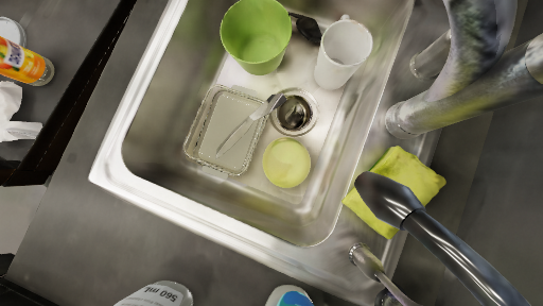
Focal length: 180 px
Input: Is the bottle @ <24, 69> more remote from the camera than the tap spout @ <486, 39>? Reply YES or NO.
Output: YES
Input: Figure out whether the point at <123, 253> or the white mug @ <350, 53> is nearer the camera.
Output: the point at <123, 253>
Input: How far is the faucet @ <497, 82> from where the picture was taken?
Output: 13.7 cm
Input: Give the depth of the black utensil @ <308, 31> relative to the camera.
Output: 41.8 cm
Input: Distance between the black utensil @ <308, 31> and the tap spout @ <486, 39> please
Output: 36.8 cm
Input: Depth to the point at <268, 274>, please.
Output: 26.0 cm
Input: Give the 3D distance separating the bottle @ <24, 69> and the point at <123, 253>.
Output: 37.1 cm
